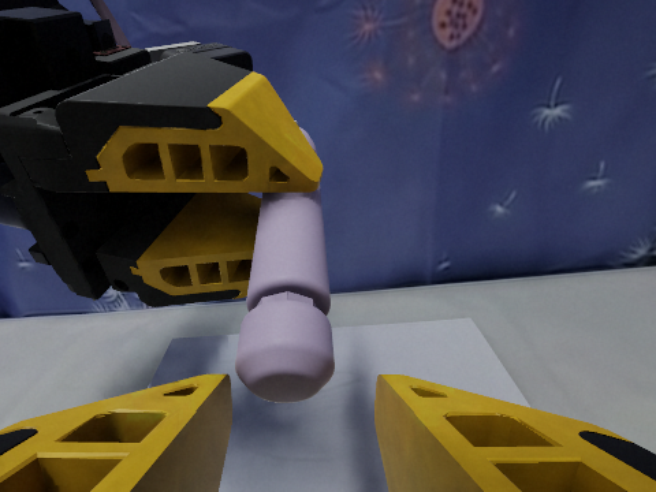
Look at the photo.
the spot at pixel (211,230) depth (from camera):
12.2 cm
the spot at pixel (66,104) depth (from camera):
7.3 cm
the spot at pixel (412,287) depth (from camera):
37.0 cm
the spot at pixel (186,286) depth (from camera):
12.0 cm
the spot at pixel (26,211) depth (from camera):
9.4 cm
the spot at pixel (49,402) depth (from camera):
27.2 cm
